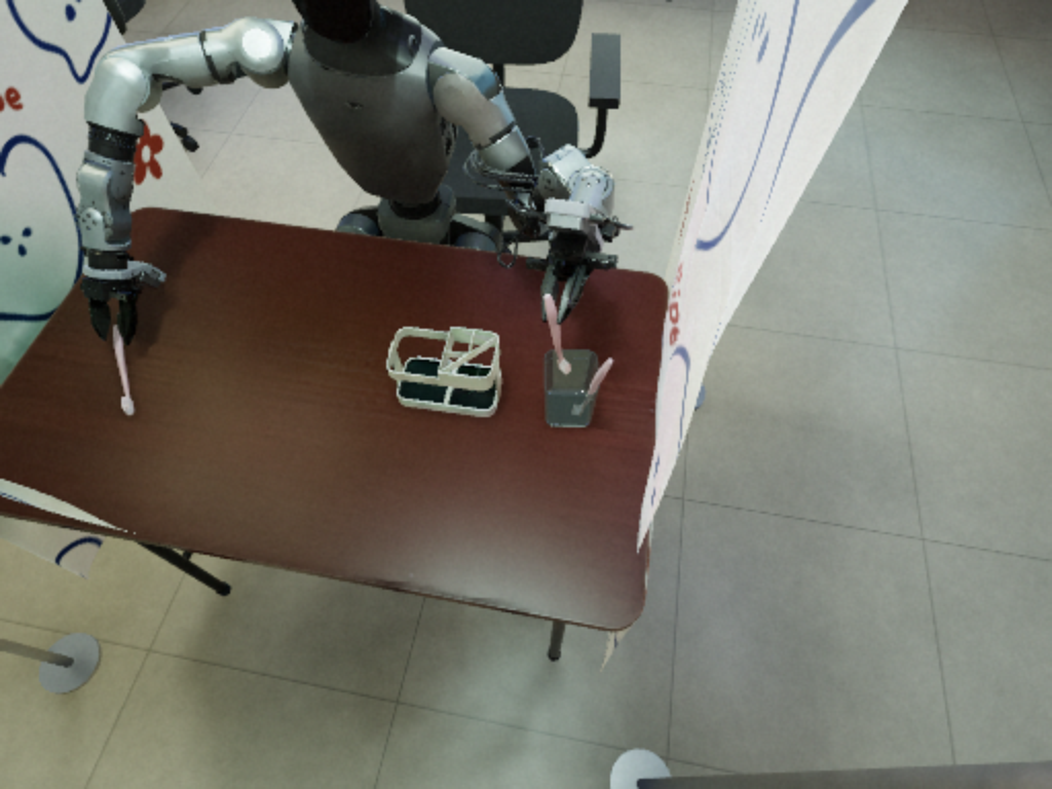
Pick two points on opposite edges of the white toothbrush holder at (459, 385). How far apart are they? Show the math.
Physical size ≈ 16.4 cm
Edge pixels: (386, 361), (501, 376)
Size in the image = √((501 - 386)² + (376 - 361)²) = 116 px
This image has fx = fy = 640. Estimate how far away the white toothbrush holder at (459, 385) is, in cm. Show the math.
Depth = focal length · physical size / size in the image = 640 · 16.4 / 116 = 90.5 cm
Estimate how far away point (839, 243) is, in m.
2.142
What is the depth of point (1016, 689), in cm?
143.0
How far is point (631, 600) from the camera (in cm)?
81.4
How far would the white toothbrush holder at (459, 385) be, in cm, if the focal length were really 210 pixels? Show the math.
Depth = focal length · physical size / size in the image = 210 · 16.4 / 116 = 29.7 cm
